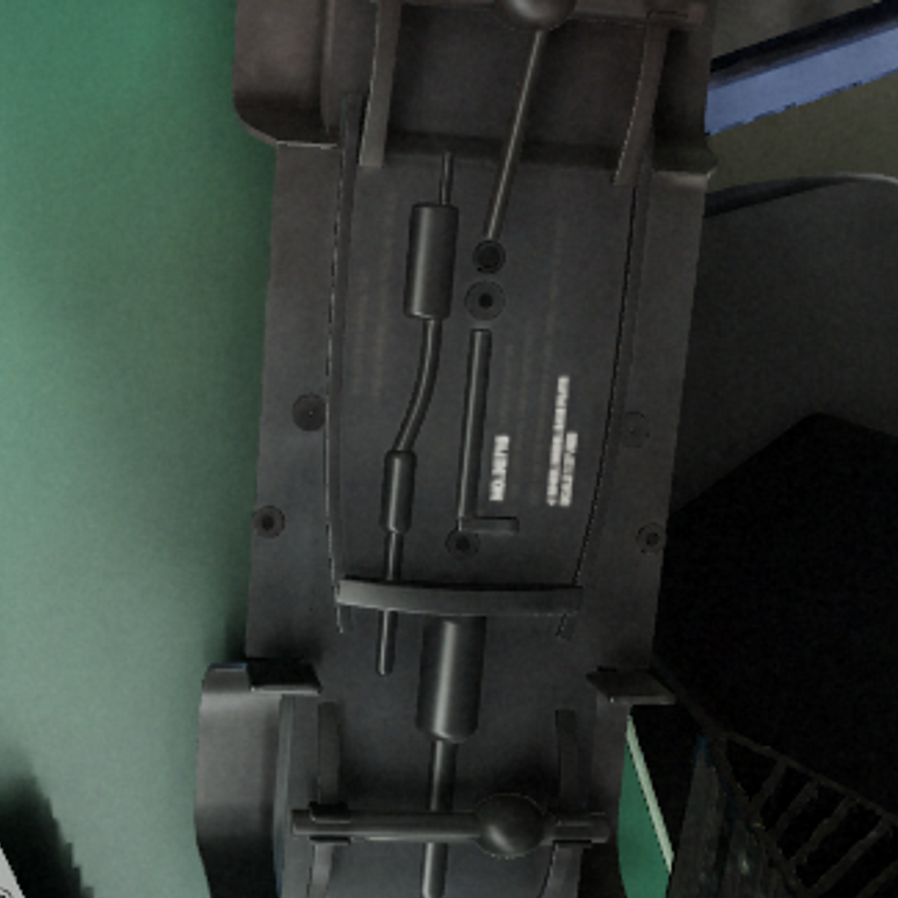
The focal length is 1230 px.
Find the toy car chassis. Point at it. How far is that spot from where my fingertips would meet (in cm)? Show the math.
Where the fingertips would meet: at (287, 761), depth ≈ 15.6 cm
Toy car chassis: at (490, 553), depth ≈ 19.9 cm
Forward = object depth − fingertip depth = 19.9 − 15.6 = 4.3 cm
Right of the fingertips ≈ 3.3 cm
Down from the fingertips ≈ -2.4 cm
Distance = √(forward² + right² + down²) = √(4.3² + 3.3² + (-2.4)²) = 5.9 cm
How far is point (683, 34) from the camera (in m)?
0.205
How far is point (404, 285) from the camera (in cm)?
19.0
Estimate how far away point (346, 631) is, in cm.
19.7
